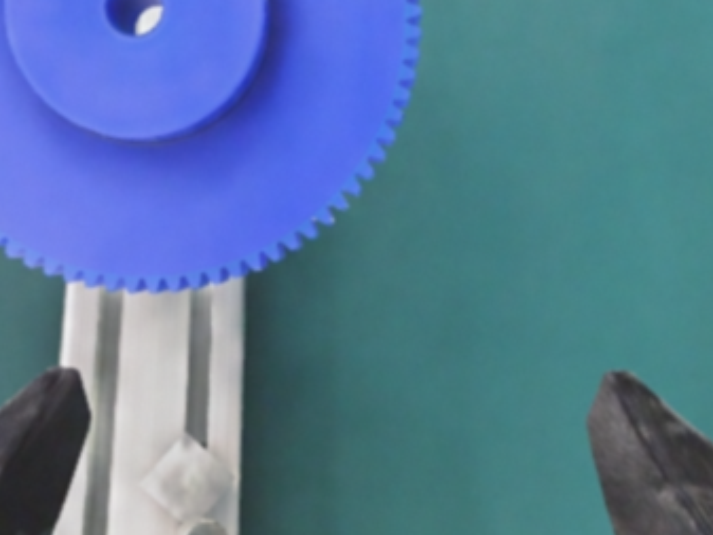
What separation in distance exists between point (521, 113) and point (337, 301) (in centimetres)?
11.8

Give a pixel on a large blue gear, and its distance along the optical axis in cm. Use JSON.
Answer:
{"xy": [43, 115], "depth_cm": 21.2}

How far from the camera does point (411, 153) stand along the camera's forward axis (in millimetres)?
394

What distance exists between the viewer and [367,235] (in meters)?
0.381

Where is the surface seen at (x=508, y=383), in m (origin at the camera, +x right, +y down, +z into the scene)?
(0.060, 0.046, 0.379)

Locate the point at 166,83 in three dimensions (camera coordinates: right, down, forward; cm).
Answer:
(-4.0, -3.9, 20.1)

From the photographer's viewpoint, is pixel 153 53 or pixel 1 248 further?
pixel 1 248

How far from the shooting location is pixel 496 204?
39.7 centimetres

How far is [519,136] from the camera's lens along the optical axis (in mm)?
407

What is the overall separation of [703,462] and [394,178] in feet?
0.934

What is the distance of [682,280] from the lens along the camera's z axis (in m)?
0.408

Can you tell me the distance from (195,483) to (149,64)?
15.8 centimetres

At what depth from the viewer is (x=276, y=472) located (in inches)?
13.83

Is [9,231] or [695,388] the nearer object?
[9,231]

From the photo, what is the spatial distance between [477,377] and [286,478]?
0.085m

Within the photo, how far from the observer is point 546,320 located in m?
0.389

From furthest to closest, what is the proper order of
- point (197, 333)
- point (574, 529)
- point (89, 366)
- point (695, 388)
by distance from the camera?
1. point (695, 388)
2. point (574, 529)
3. point (197, 333)
4. point (89, 366)

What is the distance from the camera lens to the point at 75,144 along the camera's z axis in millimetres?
212
